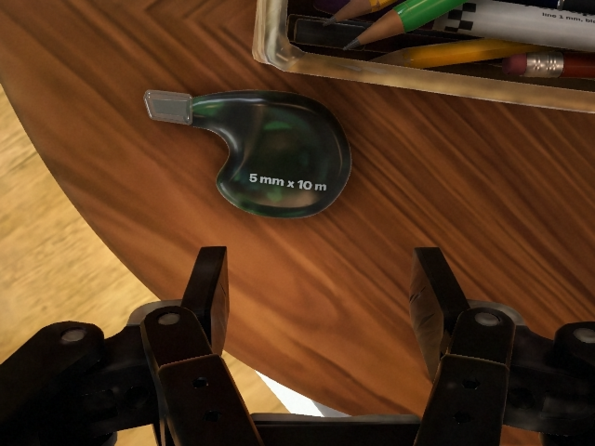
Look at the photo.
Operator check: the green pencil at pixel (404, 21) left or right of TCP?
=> right
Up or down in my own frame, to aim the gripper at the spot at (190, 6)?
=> up
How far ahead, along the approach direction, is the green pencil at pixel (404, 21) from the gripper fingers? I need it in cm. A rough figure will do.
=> 3
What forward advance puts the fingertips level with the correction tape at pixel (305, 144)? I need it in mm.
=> 80
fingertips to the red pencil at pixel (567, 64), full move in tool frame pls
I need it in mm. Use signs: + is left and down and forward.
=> (-83, -50, 53)
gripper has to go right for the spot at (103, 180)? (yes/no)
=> no
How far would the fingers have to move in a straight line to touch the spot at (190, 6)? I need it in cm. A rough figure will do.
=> 13
